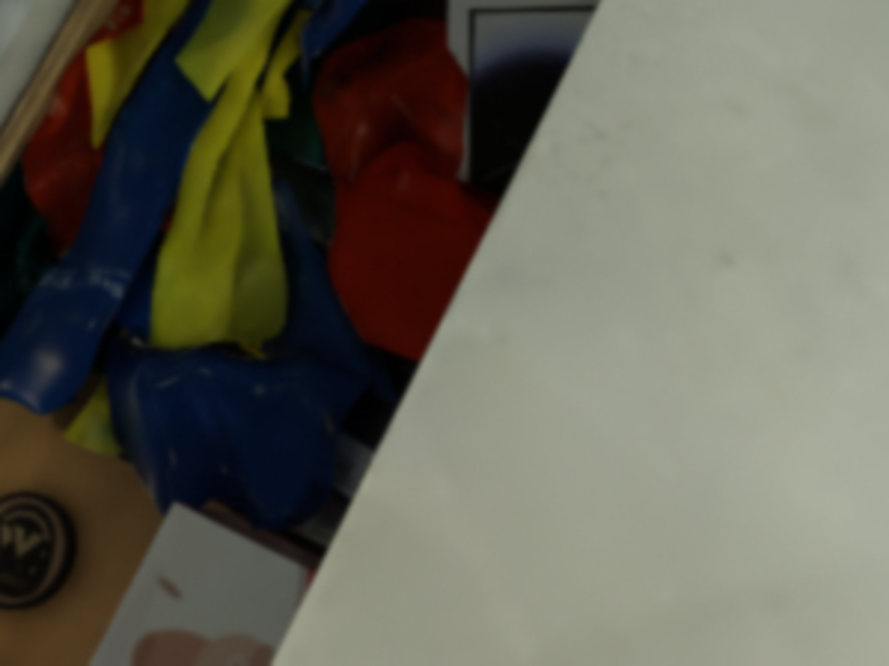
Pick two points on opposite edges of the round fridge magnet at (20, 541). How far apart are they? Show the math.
Real span: about 6.2 cm
Edges: (20, 491), (20, 609)
Span in the image = 609 - 491 = 118 px
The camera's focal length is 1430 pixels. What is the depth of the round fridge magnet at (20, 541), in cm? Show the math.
Distance = focal length * real span / span in the image = 1430 * 6.2 / 118 = 75.1 cm
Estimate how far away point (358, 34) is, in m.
0.790
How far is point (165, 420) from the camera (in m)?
0.710
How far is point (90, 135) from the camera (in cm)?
76.2
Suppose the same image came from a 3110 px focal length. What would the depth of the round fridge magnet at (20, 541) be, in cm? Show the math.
Distance = focal length * real span / span in the image = 3110 * 6.2 / 118 = 163.4 cm
